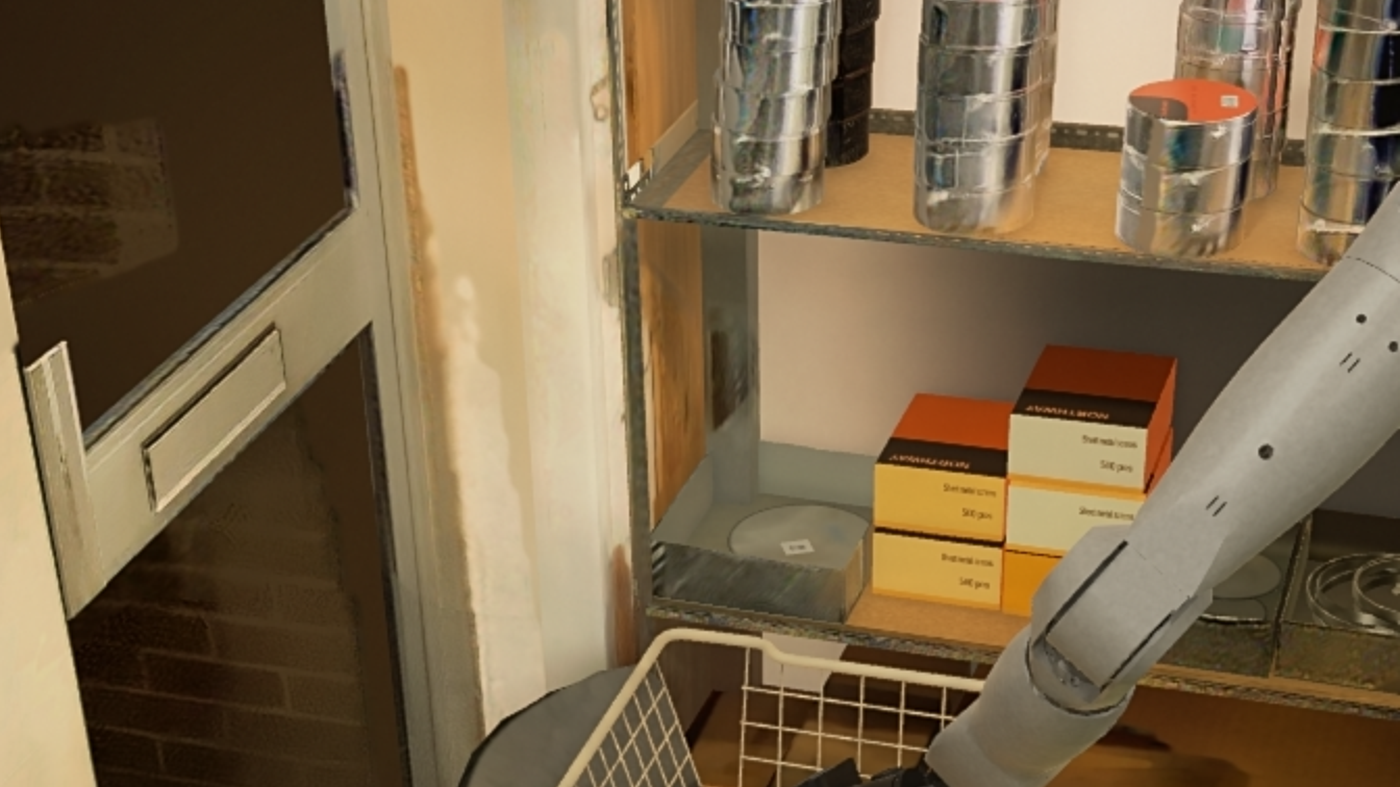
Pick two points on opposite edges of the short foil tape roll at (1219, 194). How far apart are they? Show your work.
True span: about 13.2 cm
Edges: (1120, 177), (1249, 185)
Span in pixels = sqrt((1249 - 1120)^2 + (185 - 177)^2) = 129 px
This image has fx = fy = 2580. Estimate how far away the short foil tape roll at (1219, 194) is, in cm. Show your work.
Depth = focal length * true span / span in pixels = 2580 * 13.2 / 129 = 264.0 cm
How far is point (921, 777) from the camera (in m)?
2.382
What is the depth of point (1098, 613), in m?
1.884
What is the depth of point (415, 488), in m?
3.300
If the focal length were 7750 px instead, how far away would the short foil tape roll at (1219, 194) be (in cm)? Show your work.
Depth = focal length * true span / span in pixels = 7750 * 13.2 / 129 = 793.0 cm
